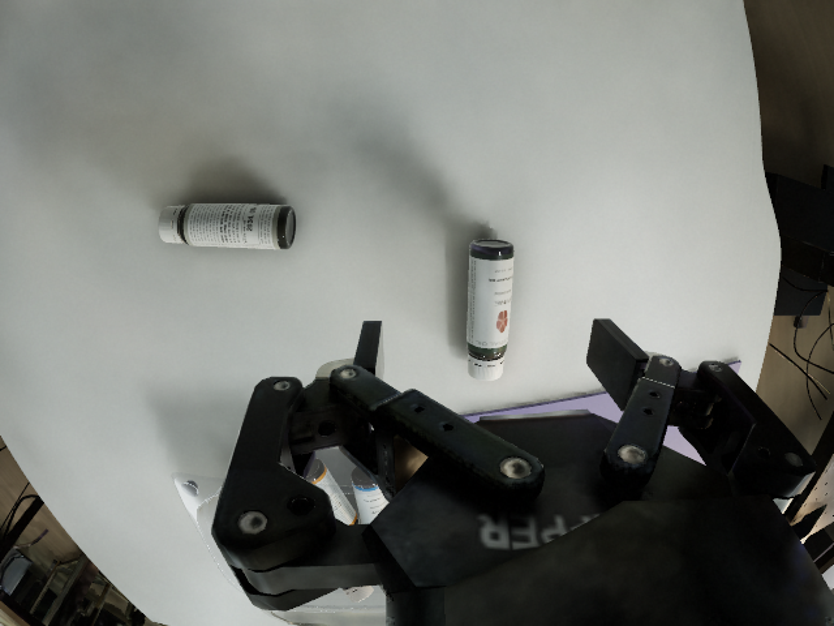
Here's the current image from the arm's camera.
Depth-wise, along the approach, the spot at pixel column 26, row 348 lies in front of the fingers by 0.065 meters.
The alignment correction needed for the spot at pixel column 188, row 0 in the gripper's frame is 0.161 meters to the left and 0.178 meters up.
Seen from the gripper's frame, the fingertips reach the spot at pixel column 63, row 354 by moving 0.318 meters to the left, 0.054 meters down and 0.064 meters forward.
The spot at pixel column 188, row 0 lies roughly 0.249 meters from the fingertips.
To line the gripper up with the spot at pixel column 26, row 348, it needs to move 0.374 meters to the left.
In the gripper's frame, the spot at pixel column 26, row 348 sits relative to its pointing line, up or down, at 0.051 meters down.
